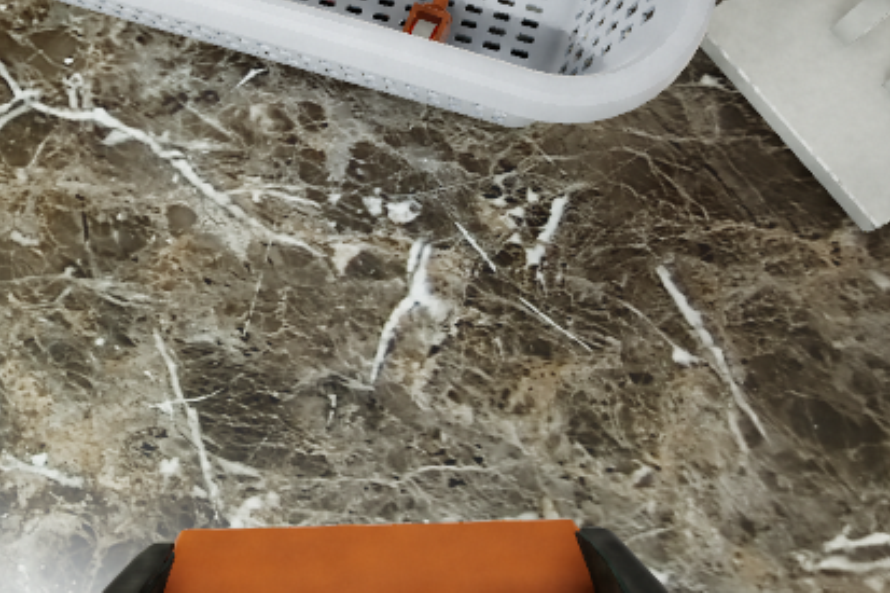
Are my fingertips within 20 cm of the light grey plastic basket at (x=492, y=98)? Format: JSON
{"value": true}
